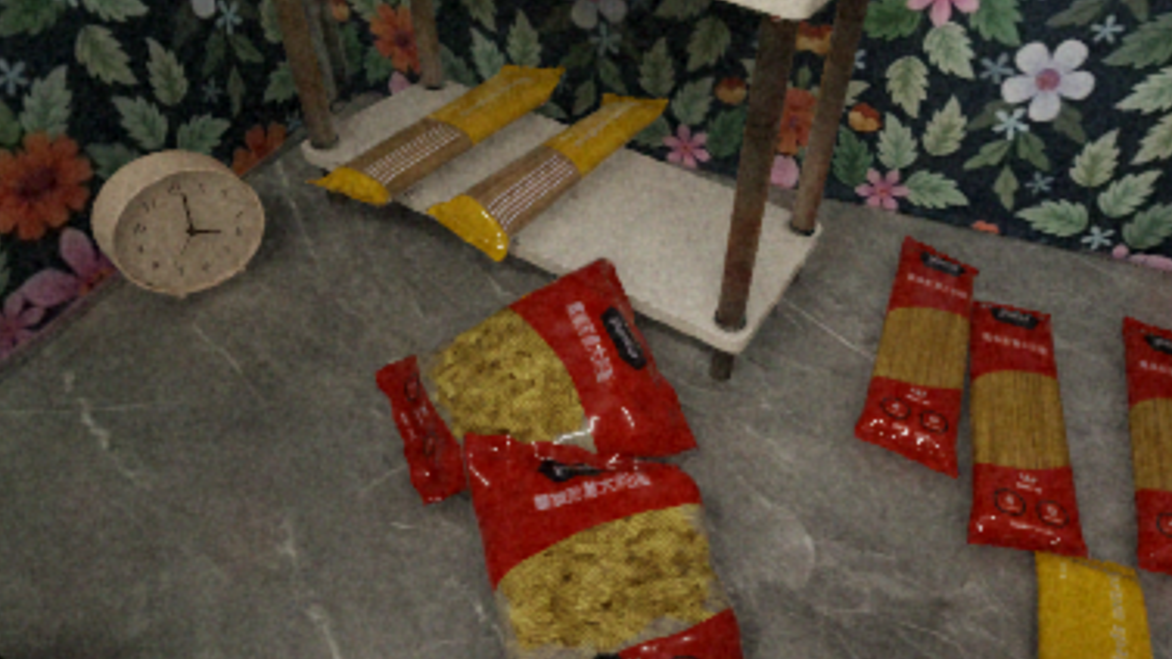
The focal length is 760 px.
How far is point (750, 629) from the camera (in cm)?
52.2
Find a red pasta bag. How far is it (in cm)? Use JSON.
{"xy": [604, 589], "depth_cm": 48.9}
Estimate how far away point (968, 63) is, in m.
0.810
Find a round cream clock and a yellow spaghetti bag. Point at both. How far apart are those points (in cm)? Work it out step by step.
Round cream clock: pixel (178, 228), depth ≈ 65.5 cm
Yellow spaghetti bag: pixel (1089, 657), depth ≈ 51.2 cm
Difference in the image plane ≈ 77.1 cm
Depth difference = 65.5 - 51.2 = 14.3 cm
Distance = √(difference in the image plane² + depth difference²) = √(77.1² + 14.3²) = 78.4 cm
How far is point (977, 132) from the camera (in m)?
0.854
